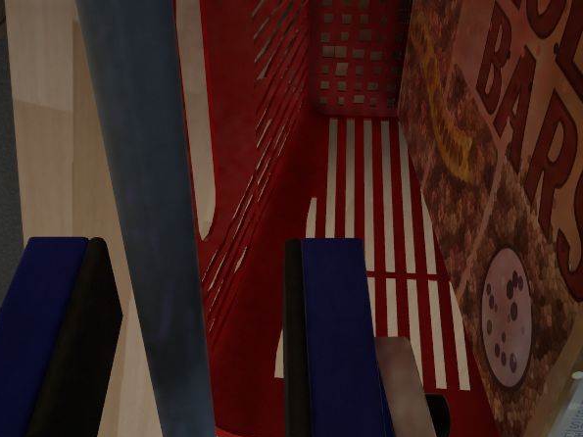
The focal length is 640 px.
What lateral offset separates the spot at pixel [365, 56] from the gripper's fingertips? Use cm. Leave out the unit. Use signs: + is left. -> -4.9
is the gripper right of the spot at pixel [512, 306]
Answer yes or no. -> no
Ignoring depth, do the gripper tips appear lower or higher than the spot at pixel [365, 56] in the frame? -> lower
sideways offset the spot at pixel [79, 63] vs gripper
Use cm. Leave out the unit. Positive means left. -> 6.8
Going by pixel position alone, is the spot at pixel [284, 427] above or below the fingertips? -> below
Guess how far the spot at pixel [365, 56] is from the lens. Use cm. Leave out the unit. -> 25.2
